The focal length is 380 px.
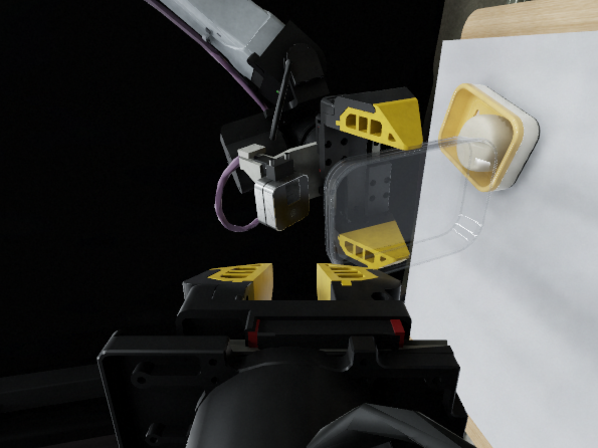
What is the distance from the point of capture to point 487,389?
0.510 m

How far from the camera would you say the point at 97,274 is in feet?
4.437

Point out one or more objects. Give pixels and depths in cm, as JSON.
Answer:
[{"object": "clear plastic container", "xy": [414, 186], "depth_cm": 29.2}]

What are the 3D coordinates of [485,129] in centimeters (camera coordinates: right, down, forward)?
(20.9, -10.6, 42.5)

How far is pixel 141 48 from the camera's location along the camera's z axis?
113.1 centimetres

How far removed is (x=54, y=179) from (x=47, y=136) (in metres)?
0.132

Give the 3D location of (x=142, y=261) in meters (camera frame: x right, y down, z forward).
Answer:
(-0.567, 0.136, 1.380)

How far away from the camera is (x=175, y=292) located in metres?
1.442

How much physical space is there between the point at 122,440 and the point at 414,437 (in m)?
0.091

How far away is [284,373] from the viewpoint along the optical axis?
0.097 meters

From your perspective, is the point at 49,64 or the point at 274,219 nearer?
the point at 274,219

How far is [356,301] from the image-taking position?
4.64 inches

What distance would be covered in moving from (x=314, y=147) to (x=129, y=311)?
4.426 ft

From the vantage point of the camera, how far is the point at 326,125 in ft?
1.009

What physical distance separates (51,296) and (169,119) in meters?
0.749

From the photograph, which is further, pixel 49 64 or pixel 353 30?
pixel 353 30

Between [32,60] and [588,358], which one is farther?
[32,60]

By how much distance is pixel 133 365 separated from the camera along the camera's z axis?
106mm
